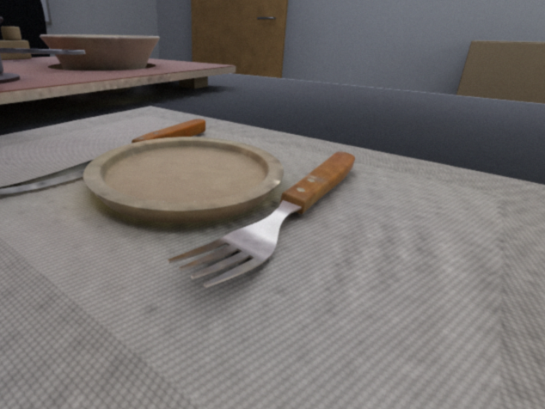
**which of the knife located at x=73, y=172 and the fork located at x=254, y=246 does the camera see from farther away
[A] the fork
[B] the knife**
[B]

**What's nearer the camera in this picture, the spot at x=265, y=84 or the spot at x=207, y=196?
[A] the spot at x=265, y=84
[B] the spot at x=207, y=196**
[B]

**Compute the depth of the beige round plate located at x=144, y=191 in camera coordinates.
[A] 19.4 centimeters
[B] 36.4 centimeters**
[A]

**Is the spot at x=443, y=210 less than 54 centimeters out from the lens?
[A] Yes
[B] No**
[A]

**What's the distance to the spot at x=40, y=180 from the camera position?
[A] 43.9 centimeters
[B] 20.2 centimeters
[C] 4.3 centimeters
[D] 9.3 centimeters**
[B]

